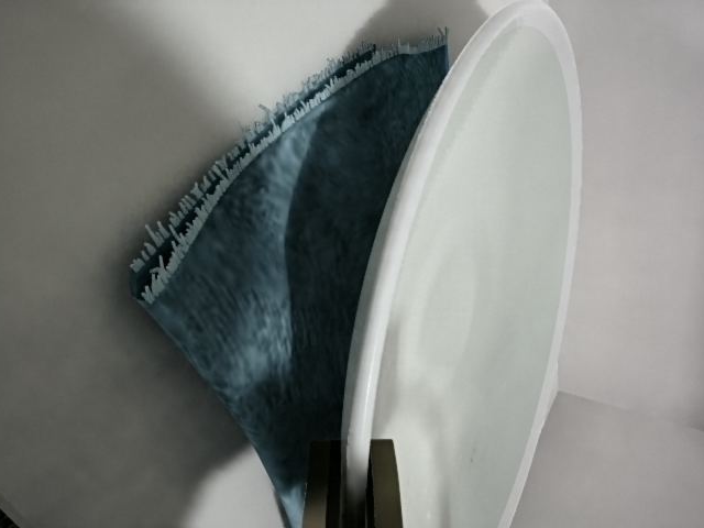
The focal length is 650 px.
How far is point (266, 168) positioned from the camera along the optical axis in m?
0.155

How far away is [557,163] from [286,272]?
5.89 inches

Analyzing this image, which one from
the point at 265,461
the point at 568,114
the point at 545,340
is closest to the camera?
the point at 265,461

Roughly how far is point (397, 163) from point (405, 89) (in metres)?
0.023

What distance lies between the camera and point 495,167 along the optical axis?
0.227 m

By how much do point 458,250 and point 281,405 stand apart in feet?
0.305

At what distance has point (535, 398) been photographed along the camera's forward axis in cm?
28.9

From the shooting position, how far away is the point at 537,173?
10.13 inches

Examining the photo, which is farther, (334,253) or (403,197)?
(334,253)

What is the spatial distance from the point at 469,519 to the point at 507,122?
148 mm

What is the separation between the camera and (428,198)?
177 mm

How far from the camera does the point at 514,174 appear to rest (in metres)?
0.244

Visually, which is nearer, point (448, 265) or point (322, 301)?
point (322, 301)

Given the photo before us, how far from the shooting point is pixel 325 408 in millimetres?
171

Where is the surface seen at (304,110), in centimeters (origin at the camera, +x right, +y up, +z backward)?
(-1.2, 3.9, -16.4)

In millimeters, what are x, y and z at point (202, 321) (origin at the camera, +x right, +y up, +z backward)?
(-29, -11, -125)

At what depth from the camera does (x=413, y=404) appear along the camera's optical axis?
20.0 centimetres
